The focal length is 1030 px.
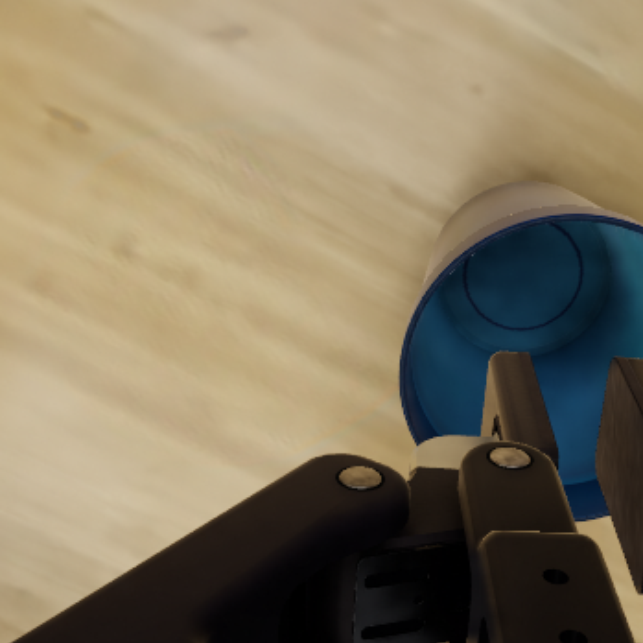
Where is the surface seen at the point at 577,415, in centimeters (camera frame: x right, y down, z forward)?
(7.1, 2.6, 28.0)

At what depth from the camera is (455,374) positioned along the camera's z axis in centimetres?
28.8

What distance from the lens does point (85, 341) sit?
0.327 m

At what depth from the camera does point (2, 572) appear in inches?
14.09

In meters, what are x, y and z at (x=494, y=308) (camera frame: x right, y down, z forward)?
(0.053, -0.004, 0.311)

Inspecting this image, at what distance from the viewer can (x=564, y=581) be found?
3.75 inches

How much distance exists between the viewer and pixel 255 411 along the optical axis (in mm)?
332

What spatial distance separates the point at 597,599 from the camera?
0.299ft

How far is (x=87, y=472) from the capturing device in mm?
343

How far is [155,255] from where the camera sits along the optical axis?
0.316 m

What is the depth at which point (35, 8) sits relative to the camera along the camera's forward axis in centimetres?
29.4

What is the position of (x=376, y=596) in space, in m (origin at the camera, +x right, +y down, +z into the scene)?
(0.006, 0.032, 0.117)

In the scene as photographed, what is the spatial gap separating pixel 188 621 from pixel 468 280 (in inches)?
8.89
